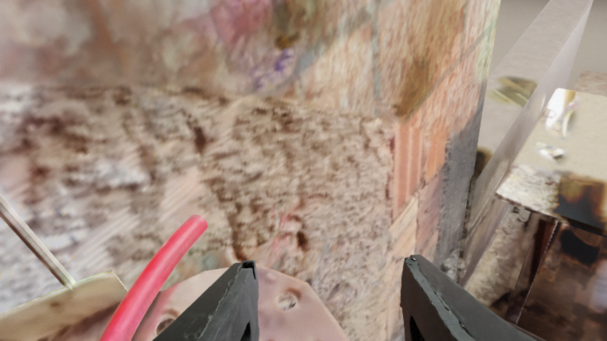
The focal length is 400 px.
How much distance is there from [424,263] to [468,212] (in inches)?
45.82

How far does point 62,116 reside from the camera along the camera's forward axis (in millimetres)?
213

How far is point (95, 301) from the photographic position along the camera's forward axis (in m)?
0.190

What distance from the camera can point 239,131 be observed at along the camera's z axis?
324mm

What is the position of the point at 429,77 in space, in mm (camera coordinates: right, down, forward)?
(198, -146, 624)

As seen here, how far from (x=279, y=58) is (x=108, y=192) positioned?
171 mm

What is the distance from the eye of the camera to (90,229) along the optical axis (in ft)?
0.807

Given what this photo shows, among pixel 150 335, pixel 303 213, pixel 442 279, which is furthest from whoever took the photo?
pixel 303 213

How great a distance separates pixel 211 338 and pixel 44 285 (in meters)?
0.226

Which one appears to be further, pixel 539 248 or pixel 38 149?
pixel 539 248

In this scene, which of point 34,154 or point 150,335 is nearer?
point 150,335

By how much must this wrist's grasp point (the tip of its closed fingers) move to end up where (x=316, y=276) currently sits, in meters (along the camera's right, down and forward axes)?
(0.011, 0.113, 0.425)

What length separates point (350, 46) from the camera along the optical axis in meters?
0.415

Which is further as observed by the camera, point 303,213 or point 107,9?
point 303,213

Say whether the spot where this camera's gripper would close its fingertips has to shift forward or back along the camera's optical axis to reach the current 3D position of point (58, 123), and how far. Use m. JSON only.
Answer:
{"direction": "forward", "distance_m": 0.116}

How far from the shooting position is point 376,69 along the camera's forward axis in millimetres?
476

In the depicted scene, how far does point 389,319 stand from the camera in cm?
88.2

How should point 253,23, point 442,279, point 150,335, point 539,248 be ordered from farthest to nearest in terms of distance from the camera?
point 539,248, point 253,23, point 150,335, point 442,279

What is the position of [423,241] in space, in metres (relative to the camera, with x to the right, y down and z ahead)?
(0.273, 0.163, 0.907)

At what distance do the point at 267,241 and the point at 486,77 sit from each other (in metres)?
0.708

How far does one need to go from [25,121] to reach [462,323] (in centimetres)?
22.0

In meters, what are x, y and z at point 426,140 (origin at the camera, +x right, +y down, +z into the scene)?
(0.219, -0.054, 0.708)

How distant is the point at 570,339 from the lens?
1.418m

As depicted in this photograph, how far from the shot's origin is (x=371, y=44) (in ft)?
1.469

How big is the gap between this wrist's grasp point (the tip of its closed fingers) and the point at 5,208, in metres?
0.129

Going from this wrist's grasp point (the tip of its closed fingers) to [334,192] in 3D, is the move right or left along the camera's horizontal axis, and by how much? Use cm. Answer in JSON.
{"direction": "right", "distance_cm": 3.2}

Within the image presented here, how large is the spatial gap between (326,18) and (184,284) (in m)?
0.271
